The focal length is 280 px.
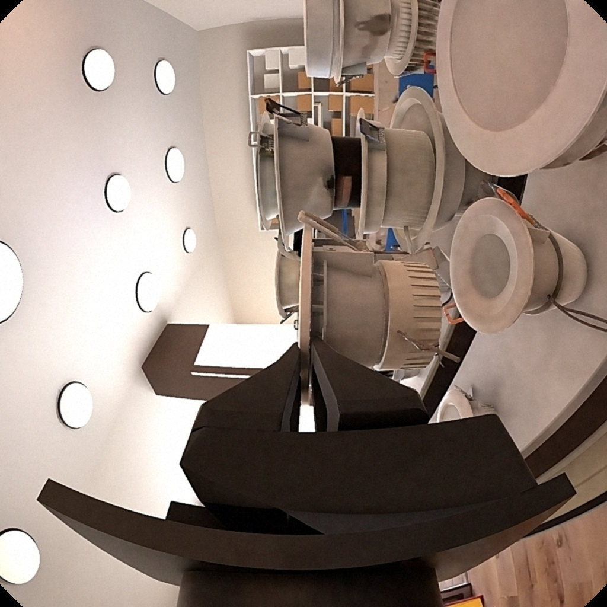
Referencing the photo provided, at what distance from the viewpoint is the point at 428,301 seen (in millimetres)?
133

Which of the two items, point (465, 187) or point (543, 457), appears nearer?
point (543, 457)

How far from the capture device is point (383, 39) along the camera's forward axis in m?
0.200

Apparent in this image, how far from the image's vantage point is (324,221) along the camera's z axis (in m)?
0.151

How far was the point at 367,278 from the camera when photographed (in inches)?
5.51

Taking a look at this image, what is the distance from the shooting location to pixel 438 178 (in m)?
0.234

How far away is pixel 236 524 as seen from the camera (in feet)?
0.213

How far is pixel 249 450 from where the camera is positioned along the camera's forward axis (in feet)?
0.159

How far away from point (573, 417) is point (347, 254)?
0.823 ft

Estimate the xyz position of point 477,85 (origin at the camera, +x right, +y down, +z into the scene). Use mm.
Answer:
(107, -134, 115)

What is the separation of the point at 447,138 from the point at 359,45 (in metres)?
0.136

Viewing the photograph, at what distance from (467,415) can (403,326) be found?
0.202 metres

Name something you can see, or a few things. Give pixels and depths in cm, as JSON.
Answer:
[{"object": "white small ring downlight", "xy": [499, 237], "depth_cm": 15.1}, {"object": "white recessed downlight", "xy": [345, 309], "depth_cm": 13.2}]

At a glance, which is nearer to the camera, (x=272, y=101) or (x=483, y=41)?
(x=483, y=41)

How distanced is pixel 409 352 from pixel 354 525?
114mm

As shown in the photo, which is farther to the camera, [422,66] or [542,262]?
[422,66]

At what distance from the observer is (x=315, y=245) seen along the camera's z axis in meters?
0.156

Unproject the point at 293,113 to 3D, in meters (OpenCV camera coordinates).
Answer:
(-0.010, -0.185, 0.235)
